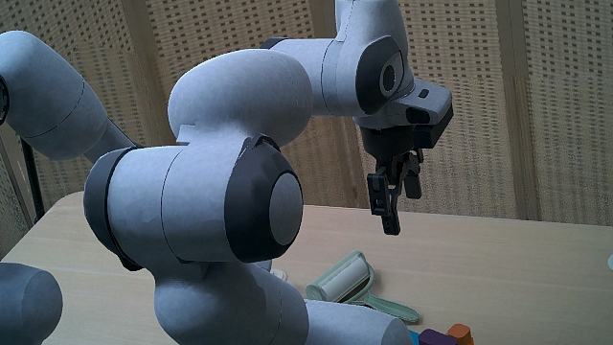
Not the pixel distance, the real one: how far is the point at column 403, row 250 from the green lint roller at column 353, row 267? About 0.13 metres
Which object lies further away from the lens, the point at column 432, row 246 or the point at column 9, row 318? The point at column 432, row 246
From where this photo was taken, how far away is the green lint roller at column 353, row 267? About 2.04 metres
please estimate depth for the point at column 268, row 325 About 1.19 metres
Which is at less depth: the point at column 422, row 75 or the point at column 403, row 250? The point at column 403, row 250
